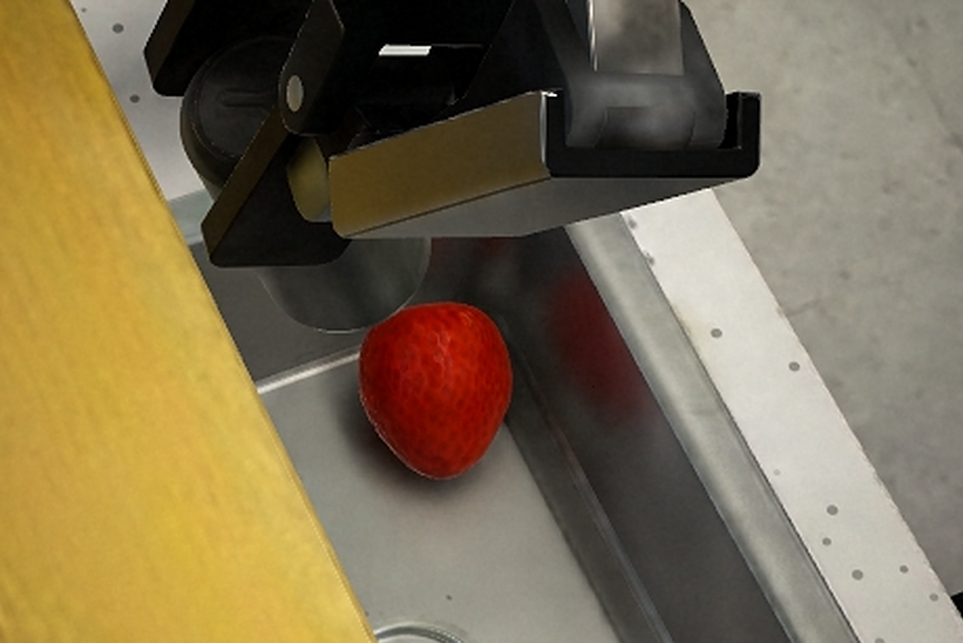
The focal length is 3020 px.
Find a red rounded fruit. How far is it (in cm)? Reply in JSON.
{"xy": [446, 348], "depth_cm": 79.7}
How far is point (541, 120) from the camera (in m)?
0.358
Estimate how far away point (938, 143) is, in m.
1.497
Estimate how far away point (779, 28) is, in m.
1.525
